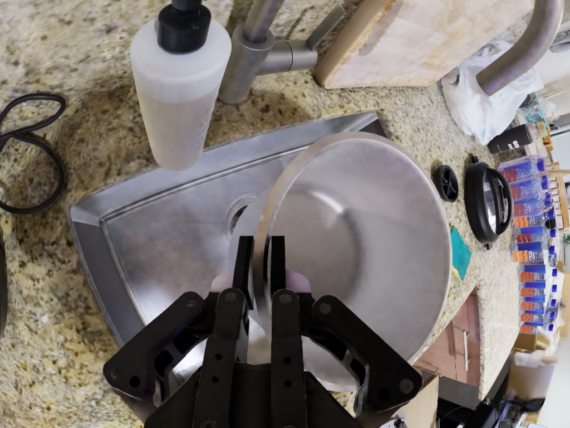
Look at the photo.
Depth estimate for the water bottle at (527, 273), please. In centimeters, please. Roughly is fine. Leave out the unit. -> 64
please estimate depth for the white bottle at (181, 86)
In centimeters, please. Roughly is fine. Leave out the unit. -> 11
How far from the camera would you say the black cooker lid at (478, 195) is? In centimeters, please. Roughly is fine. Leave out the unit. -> 47
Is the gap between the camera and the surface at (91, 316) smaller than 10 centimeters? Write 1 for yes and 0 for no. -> 0
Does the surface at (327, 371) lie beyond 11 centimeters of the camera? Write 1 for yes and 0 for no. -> 1
